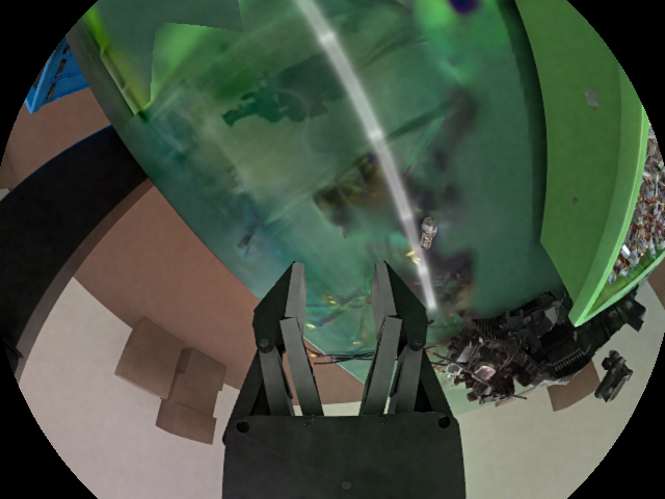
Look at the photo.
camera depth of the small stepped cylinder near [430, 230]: 7 inches.
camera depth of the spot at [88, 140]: 8 inches.
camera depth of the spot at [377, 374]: 3 inches.
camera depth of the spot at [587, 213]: 4 inches.
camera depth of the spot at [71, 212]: 7 inches.
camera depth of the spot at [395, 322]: 4 inches.
